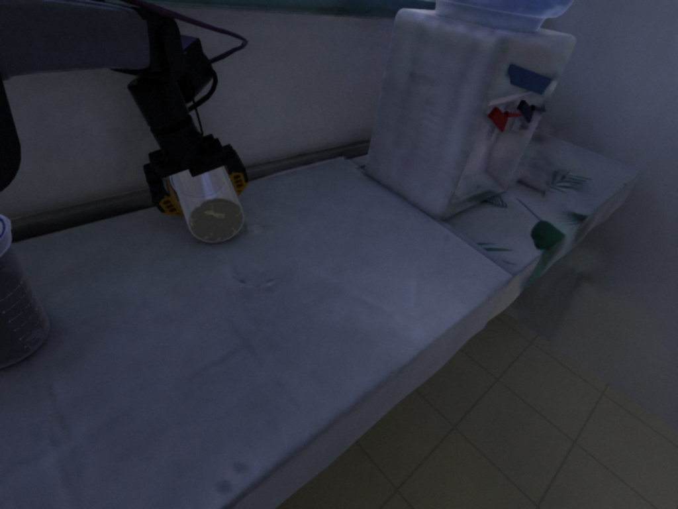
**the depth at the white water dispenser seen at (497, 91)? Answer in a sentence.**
In this image, the depth of the white water dispenser seen at (497, 91) is roughly 600 millimetres.

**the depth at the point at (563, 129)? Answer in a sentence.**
In this image, the depth of the point at (563, 129) is roughly 1297 millimetres.

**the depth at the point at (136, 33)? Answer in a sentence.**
In this image, the depth of the point at (136, 33) is roughly 366 millimetres.

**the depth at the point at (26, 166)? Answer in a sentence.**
In this image, the depth of the point at (26, 166) is roughly 515 millimetres.

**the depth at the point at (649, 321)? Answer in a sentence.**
In this image, the depth of the point at (649, 321) is roughly 1299 millimetres.

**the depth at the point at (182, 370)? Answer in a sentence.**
In this image, the depth of the point at (182, 370) is roughly 414 millimetres.

